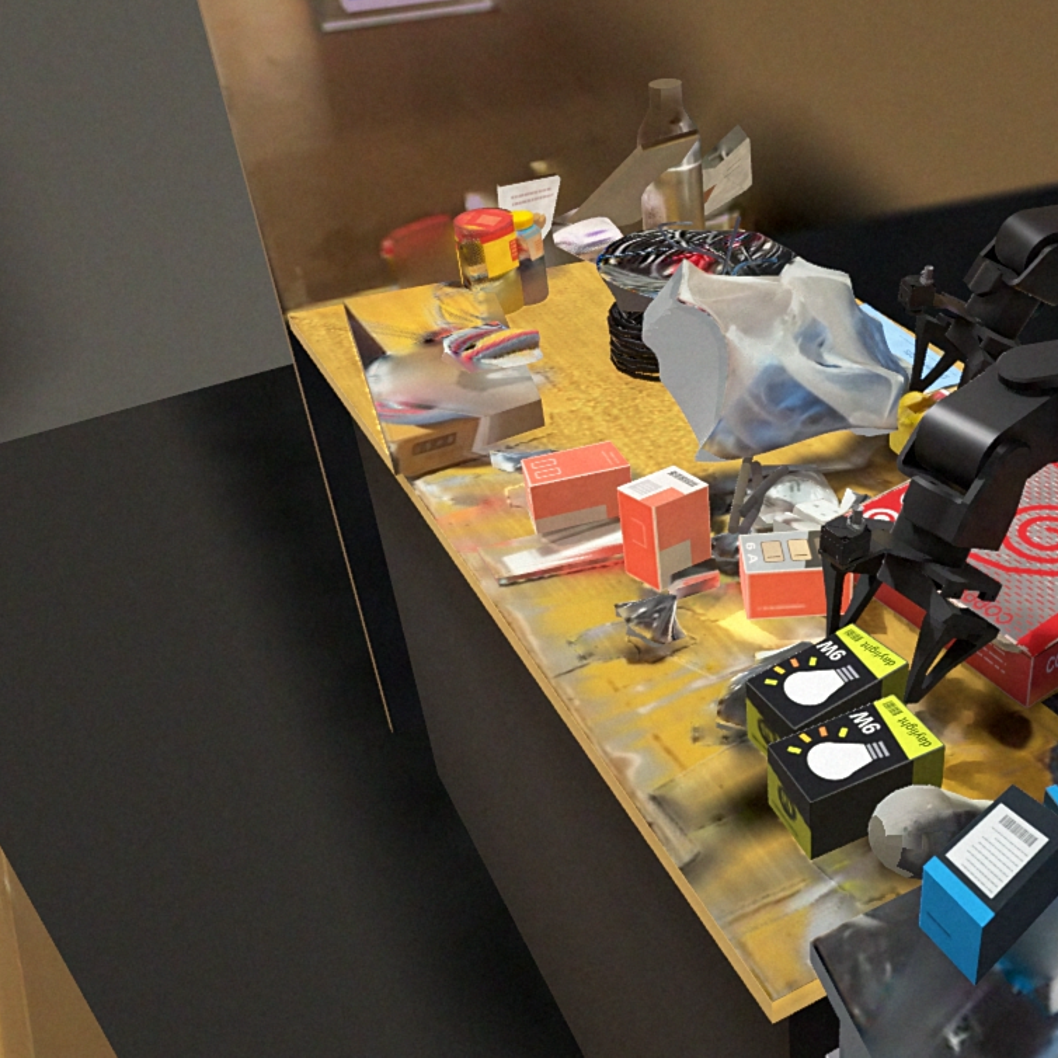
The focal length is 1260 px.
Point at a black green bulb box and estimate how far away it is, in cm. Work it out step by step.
Pixel: (874, 758)
Endpoints: (773, 809), (937, 738)
Apparent size = √((937 - 773)² + (809 - 738)²) = 179 px
Actual size ≈ 12.2 cm
Depth = focal length · actual size / apparent size = 1260 · 12.2 / 179 = 85.9 cm
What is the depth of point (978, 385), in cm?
87.9
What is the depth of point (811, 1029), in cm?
79.4
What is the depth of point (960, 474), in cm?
85.4
